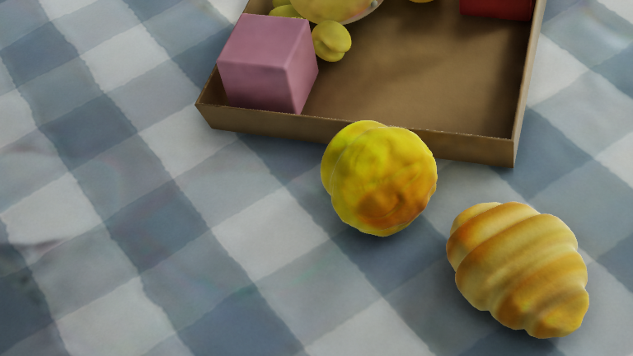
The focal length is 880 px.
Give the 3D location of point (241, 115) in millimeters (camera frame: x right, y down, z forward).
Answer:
(-49, -41, 576)

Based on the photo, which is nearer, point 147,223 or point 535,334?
point 535,334

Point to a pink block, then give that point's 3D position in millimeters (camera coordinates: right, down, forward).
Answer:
(273, 74), at (-27, -66, 557)

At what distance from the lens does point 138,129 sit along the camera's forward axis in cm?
61.0

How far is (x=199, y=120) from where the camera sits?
0.607 metres

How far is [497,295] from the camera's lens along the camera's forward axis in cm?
44.8

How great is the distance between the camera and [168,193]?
22.38 inches

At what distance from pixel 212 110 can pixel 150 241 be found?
3.84 inches

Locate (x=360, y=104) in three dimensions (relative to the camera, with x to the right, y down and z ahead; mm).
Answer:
(30, -49, 589)

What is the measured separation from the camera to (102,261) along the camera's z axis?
54.1cm

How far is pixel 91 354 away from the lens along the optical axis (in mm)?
499

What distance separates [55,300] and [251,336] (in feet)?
0.415

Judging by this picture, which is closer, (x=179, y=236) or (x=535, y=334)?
(x=535, y=334)

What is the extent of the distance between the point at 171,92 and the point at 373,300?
23.1 cm

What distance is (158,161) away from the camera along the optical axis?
0.587 m

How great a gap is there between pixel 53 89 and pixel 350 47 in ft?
0.727

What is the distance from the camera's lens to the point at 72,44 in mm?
680

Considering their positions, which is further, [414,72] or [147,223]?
[414,72]
